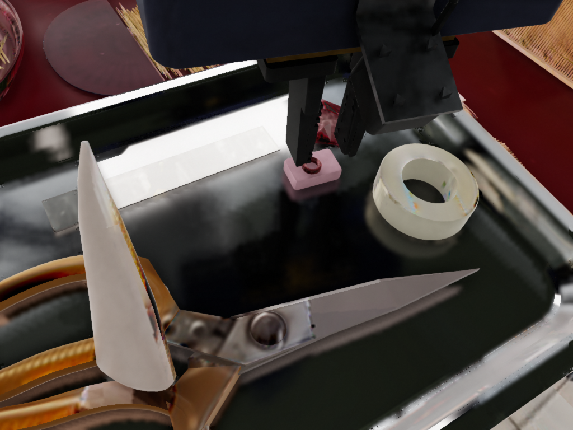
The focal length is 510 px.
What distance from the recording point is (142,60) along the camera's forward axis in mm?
298

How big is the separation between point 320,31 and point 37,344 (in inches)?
6.13

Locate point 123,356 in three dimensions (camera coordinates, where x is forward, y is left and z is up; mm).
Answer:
(171, 54, -48)

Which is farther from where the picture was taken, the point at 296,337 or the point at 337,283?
the point at 337,283

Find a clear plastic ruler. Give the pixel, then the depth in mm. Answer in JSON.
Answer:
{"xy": [175, 167], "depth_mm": 251}

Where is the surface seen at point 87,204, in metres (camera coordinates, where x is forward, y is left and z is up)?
(0.149, 0.058, 0.003)

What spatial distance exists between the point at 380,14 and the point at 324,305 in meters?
0.11

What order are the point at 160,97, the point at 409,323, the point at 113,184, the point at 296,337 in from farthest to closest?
the point at 160,97
the point at 113,184
the point at 409,323
the point at 296,337

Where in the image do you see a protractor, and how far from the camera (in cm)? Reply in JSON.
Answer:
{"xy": [88, 28], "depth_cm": 30.9}

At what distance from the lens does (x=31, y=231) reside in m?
0.22

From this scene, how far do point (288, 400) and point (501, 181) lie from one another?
0.15 meters

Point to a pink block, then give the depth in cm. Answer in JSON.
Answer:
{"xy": [330, 167], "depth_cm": 25.3}

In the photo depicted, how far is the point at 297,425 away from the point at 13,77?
233mm

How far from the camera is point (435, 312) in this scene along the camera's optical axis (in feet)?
0.73

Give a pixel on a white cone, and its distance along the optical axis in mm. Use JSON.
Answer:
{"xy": [126, 360], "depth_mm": 171}

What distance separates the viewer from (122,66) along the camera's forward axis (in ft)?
0.96

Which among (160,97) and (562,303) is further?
(160,97)

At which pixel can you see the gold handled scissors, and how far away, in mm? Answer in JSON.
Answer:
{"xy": [225, 364], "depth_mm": 191}

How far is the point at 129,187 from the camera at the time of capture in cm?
24.1

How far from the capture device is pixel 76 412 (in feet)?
0.57

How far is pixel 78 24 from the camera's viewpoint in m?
0.31

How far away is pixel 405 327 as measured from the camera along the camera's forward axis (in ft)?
0.71
